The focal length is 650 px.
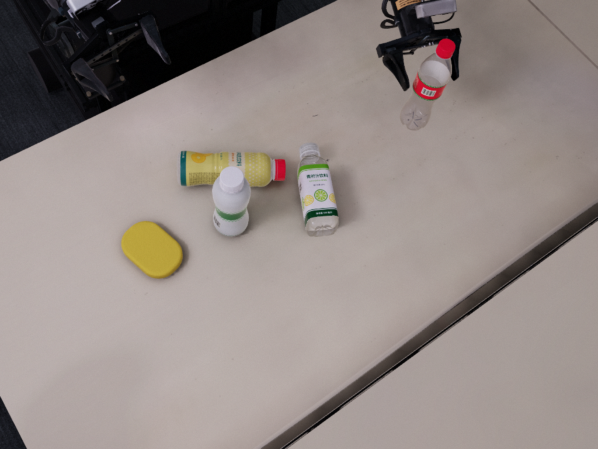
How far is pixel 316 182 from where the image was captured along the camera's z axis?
46.67 inches

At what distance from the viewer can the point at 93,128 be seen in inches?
49.26

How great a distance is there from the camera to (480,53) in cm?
143.2

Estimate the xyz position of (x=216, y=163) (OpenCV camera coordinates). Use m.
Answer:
(-0.148, -0.110, 1.177)

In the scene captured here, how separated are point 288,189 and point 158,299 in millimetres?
319

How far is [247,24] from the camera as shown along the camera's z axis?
1.733 metres

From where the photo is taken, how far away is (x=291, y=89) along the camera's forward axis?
133.9 cm

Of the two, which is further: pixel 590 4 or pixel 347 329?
pixel 590 4

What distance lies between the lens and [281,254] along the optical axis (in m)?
1.182

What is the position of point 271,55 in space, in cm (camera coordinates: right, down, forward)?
(-5.7, -35.5, 137.0)

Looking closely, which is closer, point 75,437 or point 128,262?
point 75,437

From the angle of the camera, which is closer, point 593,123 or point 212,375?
point 212,375

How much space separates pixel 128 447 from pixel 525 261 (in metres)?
0.777

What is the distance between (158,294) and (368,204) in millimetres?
424

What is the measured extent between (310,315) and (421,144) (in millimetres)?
431

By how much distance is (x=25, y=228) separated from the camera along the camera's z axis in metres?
1.152

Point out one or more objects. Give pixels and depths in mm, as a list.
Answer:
- juice bottle [322, 190]: 1179 mm
- clear soda bottle [430, 79]: 1173 mm
- yellow block [155, 252]: 1137 mm

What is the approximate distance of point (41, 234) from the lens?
1.150 metres
